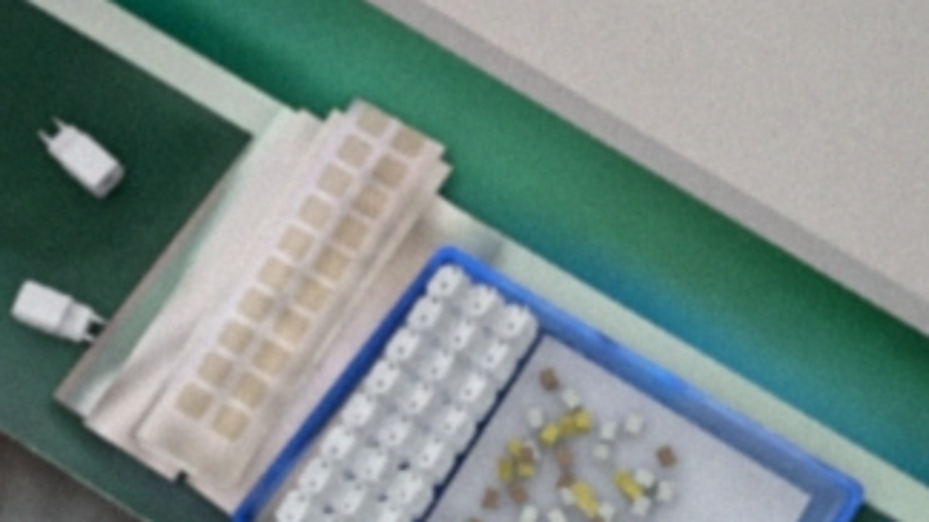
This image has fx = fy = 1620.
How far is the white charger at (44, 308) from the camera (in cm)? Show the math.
Real span ≈ 6.7 cm
Edges: (17, 298), (88, 326)
Apparent span = √((88 − 17)² + (326 − 298)²) = 76 px
Distance from the camera = focal length × real span / apparent span = 1620 × 6.7 / 76 = 142.8 cm
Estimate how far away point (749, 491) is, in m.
1.424
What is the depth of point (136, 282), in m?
1.466
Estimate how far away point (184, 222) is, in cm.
147.9
